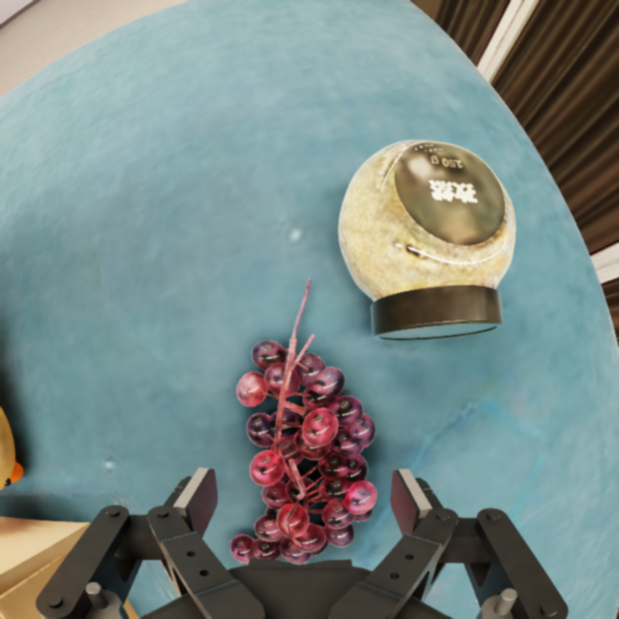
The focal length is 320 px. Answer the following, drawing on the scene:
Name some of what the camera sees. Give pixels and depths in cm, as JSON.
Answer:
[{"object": "jar", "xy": [448, 208], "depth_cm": 12.5}]

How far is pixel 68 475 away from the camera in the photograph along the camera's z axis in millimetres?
169

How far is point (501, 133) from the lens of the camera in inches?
8.81

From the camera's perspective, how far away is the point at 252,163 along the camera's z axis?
213mm

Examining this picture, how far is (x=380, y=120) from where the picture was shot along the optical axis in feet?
0.73

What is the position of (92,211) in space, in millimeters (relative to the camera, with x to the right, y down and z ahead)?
(-173, -78, 208)

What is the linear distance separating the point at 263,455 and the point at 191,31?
421 mm

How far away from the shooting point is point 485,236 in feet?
0.40

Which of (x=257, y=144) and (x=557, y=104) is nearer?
(x=257, y=144)

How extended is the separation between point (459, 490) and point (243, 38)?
44.1 cm

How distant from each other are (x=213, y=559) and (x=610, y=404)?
0.30 metres

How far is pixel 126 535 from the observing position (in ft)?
0.27

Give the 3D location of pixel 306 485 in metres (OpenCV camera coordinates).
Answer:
(-0.002, 0.095, 0.156)

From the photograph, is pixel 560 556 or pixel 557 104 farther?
pixel 557 104

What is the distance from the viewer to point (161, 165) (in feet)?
0.70

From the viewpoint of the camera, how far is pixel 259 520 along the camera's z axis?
152 millimetres

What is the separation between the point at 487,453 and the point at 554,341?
9.6cm

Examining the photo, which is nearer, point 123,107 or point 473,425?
point 473,425
